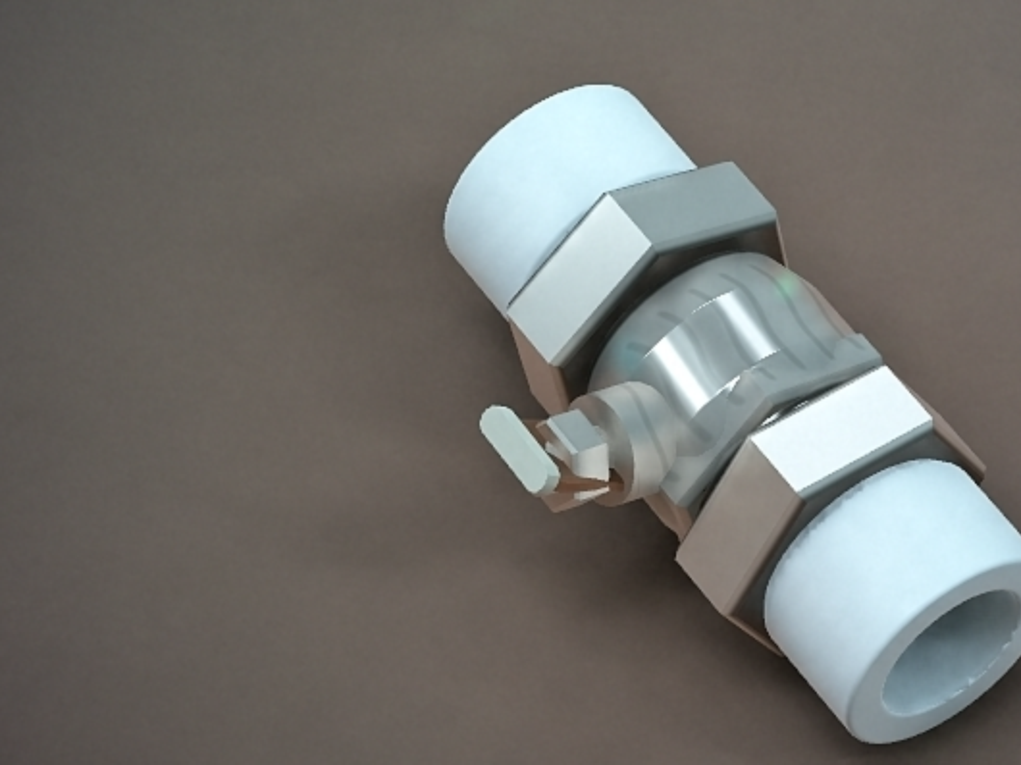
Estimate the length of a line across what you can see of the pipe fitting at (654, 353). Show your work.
Actual size ≈ 10.3 cm
Endpoints: (484, 146), (951, 716)
Size in the image = √((951 − 484)² + (716 − 146)²) = 737 px
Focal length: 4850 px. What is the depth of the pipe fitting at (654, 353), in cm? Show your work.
Depth = focal length × actual size ÷ size in the image = 4850 × 10.3 ÷ 737 = 67.8 cm
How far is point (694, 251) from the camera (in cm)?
66.1
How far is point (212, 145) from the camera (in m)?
0.724
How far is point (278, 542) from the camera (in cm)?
67.5
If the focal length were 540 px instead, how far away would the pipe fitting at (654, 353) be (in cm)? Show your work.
Depth = focal length × actual size ÷ size in the image = 540 × 10.3 ÷ 737 = 7.5 cm
